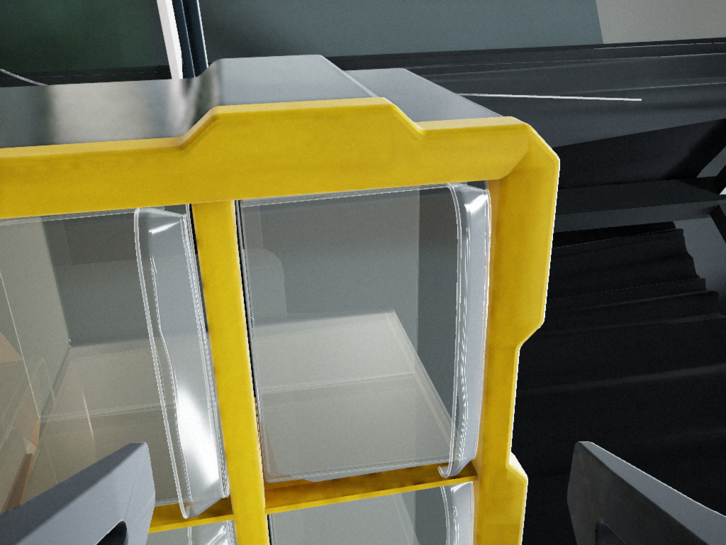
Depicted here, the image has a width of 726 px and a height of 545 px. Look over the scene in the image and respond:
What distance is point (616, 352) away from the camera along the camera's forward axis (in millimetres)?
1680

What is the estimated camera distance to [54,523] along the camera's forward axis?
89mm

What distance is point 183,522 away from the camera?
23.7cm

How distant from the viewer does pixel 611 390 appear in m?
1.594

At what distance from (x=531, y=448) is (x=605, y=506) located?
1508 mm

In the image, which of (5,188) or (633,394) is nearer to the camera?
(5,188)

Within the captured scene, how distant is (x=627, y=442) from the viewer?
1.550 meters

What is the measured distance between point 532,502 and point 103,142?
57.21 inches

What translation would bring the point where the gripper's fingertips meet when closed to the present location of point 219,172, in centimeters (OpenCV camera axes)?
(-3.9, -6.5, 5.5)

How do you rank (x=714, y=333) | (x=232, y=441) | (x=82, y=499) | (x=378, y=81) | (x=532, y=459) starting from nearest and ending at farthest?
(x=82, y=499), (x=232, y=441), (x=378, y=81), (x=532, y=459), (x=714, y=333)

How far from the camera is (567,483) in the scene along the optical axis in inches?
58.71

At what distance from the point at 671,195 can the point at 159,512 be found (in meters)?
1.773

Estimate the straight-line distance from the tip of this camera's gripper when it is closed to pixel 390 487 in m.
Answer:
0.131

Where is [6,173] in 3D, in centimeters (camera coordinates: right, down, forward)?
(-9.2, -2.6, 17.1)

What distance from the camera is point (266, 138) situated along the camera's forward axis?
181mm

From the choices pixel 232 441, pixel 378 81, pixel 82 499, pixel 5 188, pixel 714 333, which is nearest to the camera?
pixel 82 499

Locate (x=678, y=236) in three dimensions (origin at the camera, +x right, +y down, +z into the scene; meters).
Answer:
(0.904, -0.102, 1.896)

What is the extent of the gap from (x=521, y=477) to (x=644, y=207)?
1.634 metres

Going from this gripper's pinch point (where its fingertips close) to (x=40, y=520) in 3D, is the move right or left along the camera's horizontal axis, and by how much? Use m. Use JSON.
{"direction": "left", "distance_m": 0.042}

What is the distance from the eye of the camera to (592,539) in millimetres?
115

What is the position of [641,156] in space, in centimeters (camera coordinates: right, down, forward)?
(70.6, -29.3, 167.6)

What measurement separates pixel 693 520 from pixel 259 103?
156 millimetres

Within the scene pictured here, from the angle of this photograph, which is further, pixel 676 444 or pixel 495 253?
pixel 676 444

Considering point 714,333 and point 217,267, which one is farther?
point 714,333

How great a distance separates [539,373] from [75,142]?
1.563 metres

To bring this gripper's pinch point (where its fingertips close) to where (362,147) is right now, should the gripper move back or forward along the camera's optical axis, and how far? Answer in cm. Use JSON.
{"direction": "forward", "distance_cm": 6.1}

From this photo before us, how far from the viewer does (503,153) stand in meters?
0.197
